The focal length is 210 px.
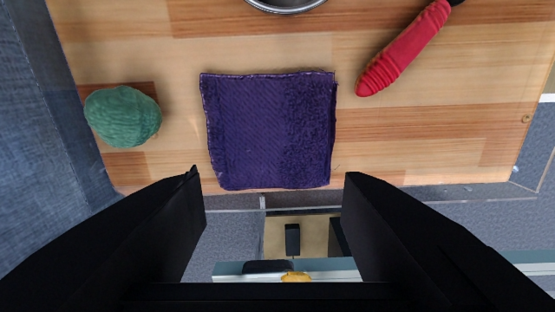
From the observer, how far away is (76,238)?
40mm

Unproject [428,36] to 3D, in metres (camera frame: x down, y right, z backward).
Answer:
(-0.087, 0.110, -0.150)

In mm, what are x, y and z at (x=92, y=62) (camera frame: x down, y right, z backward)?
(-76, -151, -169)

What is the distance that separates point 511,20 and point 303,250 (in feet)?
2.931

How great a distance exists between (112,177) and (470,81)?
338 mm

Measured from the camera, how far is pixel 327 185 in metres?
0.208

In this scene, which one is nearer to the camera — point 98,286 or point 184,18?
point 98,286

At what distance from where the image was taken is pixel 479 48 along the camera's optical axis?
0.166 metres

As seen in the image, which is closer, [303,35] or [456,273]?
[456,273]

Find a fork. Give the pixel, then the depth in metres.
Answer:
[388,61], 0.155 metres

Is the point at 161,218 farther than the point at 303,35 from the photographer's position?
No

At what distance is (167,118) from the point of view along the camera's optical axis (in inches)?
7.27

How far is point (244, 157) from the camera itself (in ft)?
0.627

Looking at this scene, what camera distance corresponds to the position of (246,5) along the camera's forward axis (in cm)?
15.6

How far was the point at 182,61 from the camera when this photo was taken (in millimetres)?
169

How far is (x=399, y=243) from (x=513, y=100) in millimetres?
238

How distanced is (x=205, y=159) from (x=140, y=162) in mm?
62

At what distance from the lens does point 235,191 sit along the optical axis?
8.27 inches
